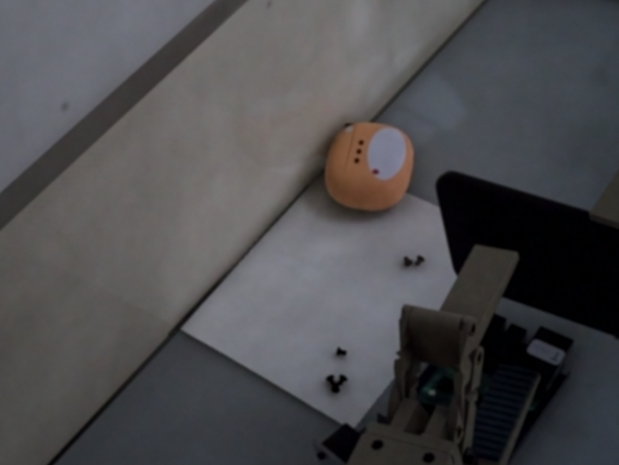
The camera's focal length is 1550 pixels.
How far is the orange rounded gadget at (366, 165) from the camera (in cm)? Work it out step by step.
Real size ≈ 5.4 cm
Edge pixels: (326, 159), (411, 173)
Apparent size = √((411 - 326)² + (173 - 159)²) = 86 px
Depth = focal length · real size / apparent size = 1550 · 5.4 / 86 = 97.3 cm
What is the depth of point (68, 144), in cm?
76.5
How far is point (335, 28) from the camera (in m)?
0.94
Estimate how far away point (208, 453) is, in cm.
86.1
